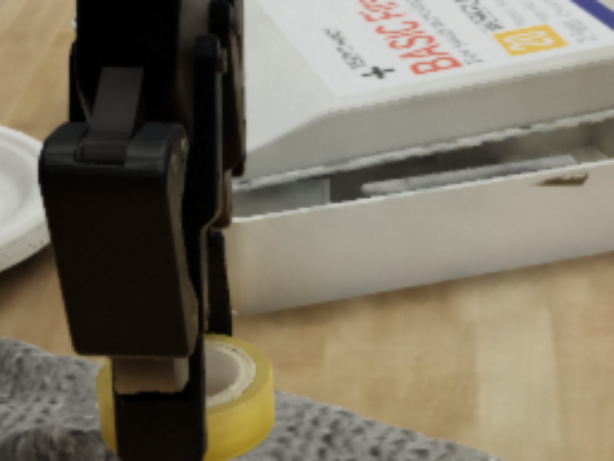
Based on this photo, what's the distance between point (342, 254) and point (27, 457)? (in cm) Tell me briefly.
Answer:
Best guess: 20.0 cm.
From where this photo was taken, how far away is point (285, 244)? (in cm) Tell me briefly.
Answer:
Somewhere near 66.0 cm.
What's the depth to point (436, 223)? (in cm) Answer in a sentence.
Answer:
That's 67.8 cm.
Seen from the camera, which is farther off, point (177, 170) or point (340, 445)? Tell me briefly.
Answer:
Farther: point (340, 445)
Next: point (342, 254) or point (27, 457), which is closer to the camera? Tell me briefly.
Answer:
Point (27, 457).
